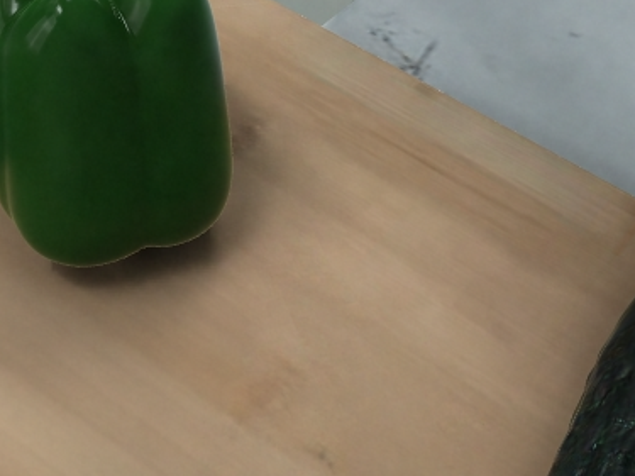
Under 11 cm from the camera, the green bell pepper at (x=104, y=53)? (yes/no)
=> No.
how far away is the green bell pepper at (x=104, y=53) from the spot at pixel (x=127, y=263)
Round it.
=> Approx. 8 cm.
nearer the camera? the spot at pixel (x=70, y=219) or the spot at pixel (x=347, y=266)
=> The spot at pixel (x=70, y=219).
